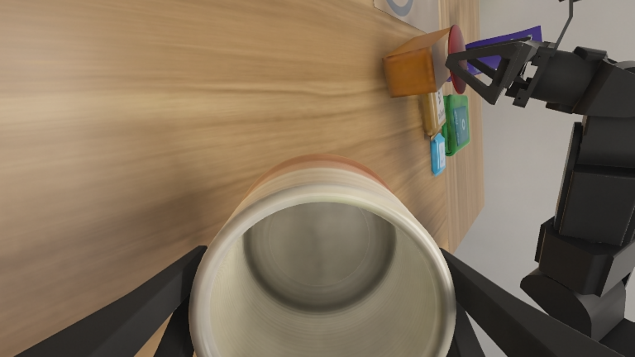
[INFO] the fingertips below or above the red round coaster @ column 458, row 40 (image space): below
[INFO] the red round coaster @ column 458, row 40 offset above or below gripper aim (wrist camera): up 34 mm
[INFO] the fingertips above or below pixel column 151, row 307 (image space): above
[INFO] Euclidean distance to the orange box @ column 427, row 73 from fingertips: 435 mm
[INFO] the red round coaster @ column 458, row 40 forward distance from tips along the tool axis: 368 mm
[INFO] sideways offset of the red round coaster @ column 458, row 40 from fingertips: right 189 mm
